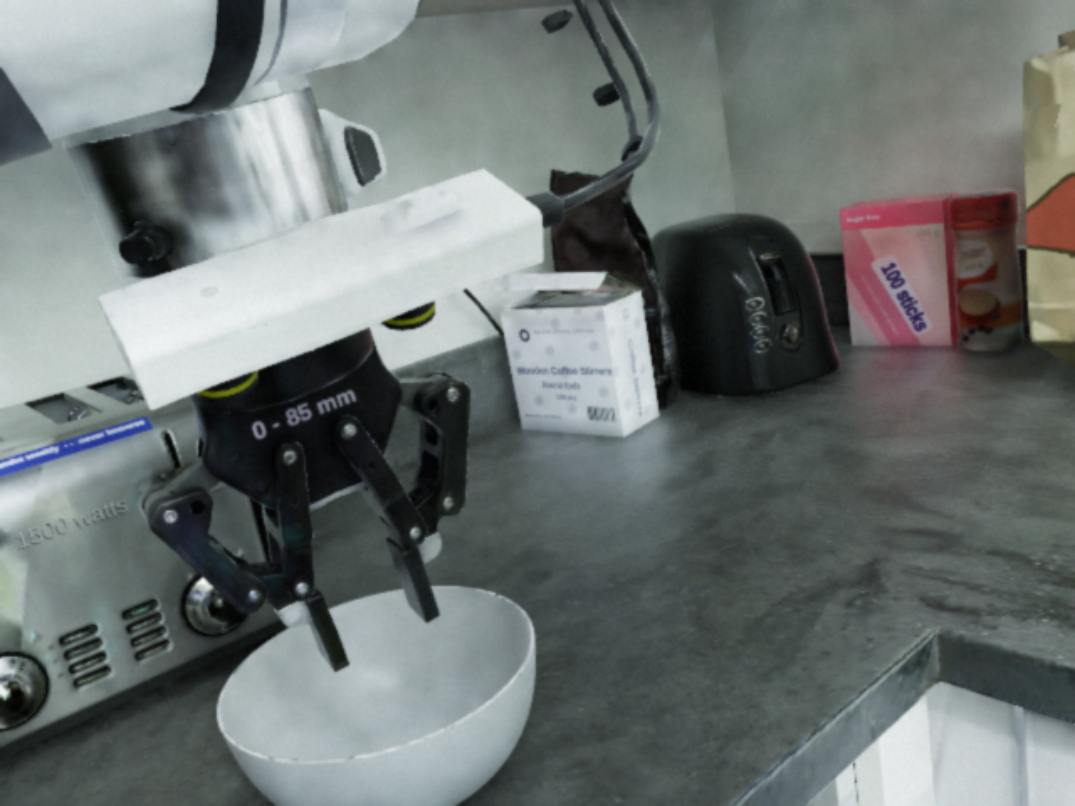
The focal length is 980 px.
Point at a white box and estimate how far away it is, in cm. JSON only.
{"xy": [560, 371], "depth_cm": 105.2}
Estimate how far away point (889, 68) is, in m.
1.177
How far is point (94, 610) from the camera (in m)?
0.638
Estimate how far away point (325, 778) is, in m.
0.447
